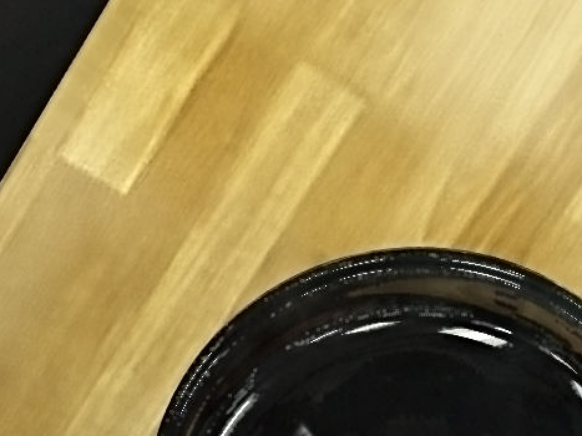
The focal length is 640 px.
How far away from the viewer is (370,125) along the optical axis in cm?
22.9

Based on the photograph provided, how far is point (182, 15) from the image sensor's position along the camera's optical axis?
238 mm

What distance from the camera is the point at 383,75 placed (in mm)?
226

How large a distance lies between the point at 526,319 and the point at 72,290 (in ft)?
0.596

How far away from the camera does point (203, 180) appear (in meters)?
0.242

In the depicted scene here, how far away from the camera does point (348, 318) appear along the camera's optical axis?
5.08 inches

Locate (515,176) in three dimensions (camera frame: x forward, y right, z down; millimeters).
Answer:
(220, 81, -15)

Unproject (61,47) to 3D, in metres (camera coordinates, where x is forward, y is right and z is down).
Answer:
(1.034, -0.330, -0.252)

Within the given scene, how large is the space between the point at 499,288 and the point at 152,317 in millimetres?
153

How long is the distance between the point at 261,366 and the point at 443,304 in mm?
39

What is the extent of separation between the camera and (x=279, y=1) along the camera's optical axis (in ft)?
0.757

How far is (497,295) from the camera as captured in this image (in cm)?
12.9

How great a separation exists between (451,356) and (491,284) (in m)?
0.020

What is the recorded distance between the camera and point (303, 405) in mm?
129

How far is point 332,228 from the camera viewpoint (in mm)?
235

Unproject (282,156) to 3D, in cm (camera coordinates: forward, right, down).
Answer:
(23.6, -0.2, -2.2)
